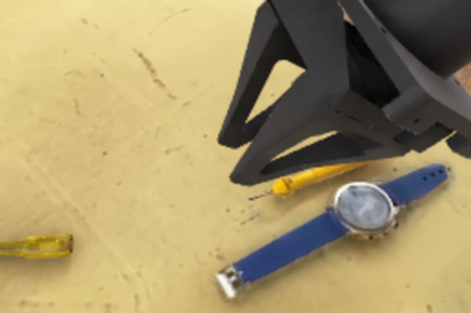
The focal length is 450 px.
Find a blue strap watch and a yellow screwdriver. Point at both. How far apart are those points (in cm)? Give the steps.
Blue strap watch: pixel (371, 217), depth ~ 25.2 cm
Yellow screwdriver: pixel (57, 248), depth ~ 25.8 cm
Offset in the image plane ~ 17.8 cm
Depth offset = 25.8 - 25.2 = 0.6 cm
Total distance = sqrt(offset in the image plane**2 + depth offset**2) = sqrt(17.8**2 + 0.6**2) = 17.8 cm
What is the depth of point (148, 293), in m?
0.250
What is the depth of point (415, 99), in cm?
13.6
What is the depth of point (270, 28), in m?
0.190
